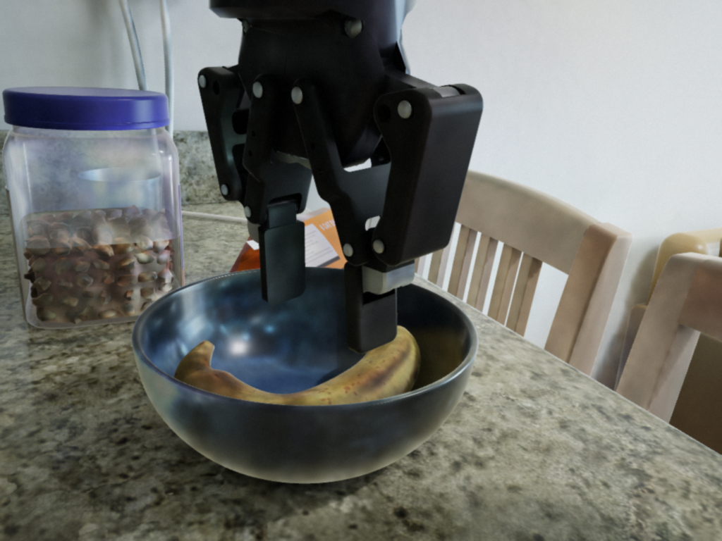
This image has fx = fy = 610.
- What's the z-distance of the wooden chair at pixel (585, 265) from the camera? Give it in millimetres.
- 570 mm
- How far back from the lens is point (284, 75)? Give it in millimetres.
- 228 mm
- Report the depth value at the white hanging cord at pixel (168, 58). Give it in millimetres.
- 772 mm
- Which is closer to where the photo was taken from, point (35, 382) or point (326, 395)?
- point (326, 395)
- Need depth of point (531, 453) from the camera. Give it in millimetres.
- 341 mm
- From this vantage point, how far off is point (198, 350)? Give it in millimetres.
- 314 mm
